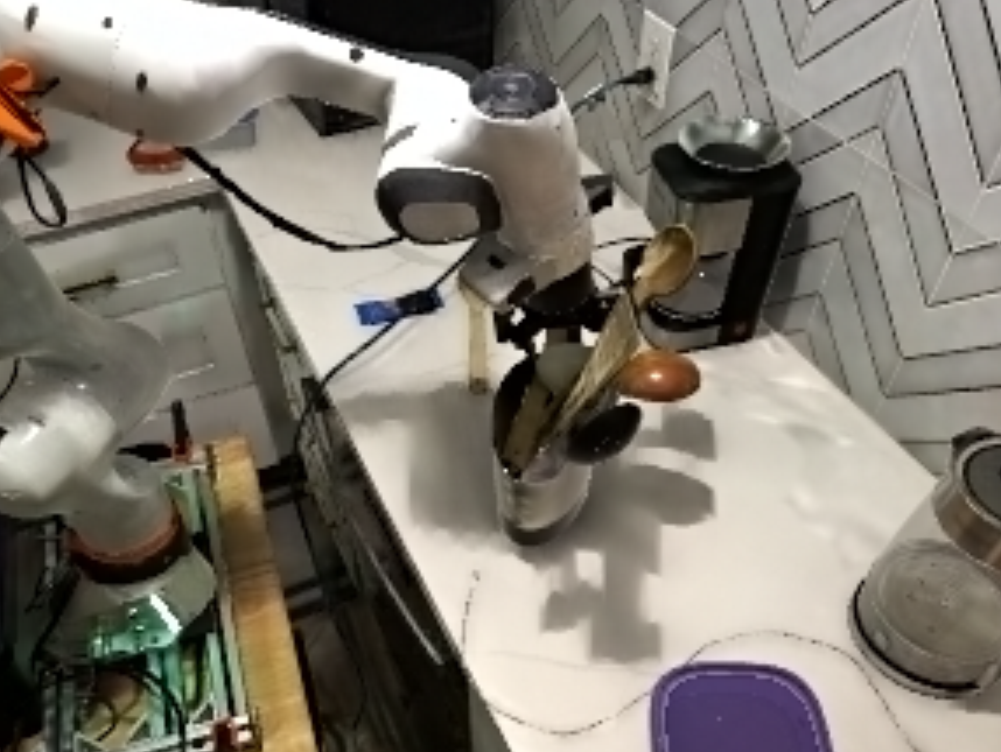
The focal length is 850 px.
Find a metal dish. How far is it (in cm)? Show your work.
Pixel: (705, 134)
Opposite edges: (683, 146), (790, 146)
Apparent span = 790 − 683 = 107 px
Actual span ≈ 12.9 cm
Distance from the camera = focal length × actual span / apparent span = 850 × 12.9 / 107 = 102.5 cm
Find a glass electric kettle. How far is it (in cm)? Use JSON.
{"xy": [957, 617], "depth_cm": 78.9}
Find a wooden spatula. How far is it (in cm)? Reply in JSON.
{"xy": [596, 372], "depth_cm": 83.7}
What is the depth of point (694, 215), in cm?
104.1
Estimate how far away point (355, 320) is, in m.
1.29
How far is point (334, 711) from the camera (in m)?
1.85
